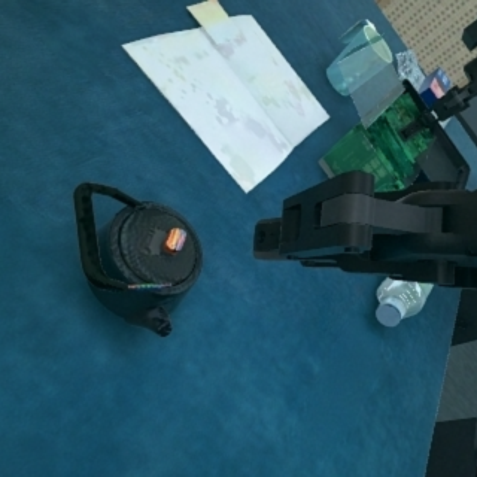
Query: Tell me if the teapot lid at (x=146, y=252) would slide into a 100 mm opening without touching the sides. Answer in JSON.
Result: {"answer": true}
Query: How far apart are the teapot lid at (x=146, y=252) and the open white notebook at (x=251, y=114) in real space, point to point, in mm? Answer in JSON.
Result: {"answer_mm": 321}
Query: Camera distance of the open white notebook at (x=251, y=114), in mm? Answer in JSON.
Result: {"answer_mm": 570}
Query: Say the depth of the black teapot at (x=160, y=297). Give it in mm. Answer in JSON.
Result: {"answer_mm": 313}
